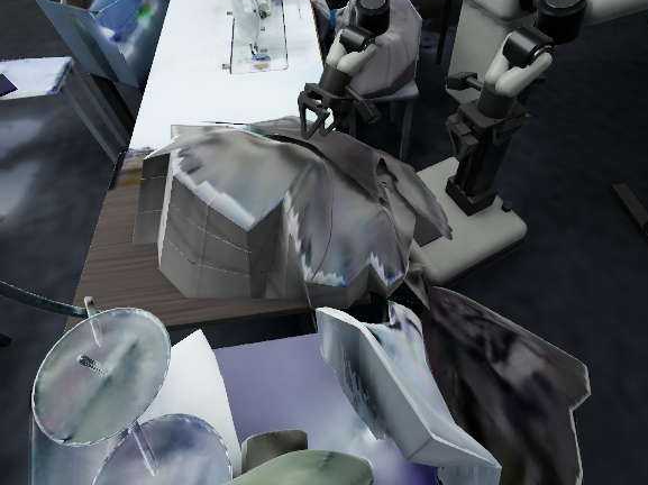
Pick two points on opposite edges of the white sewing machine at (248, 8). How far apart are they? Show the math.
Actual size: about 21.3 cm
Edge pixels: (227, 12), (282, 2)
Size in the image = sqrt((282 - 227)^2 + (12 - 2)^2) = 56 px
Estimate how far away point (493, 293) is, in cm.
154.0
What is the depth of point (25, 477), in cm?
118.8
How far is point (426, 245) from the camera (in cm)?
144.5
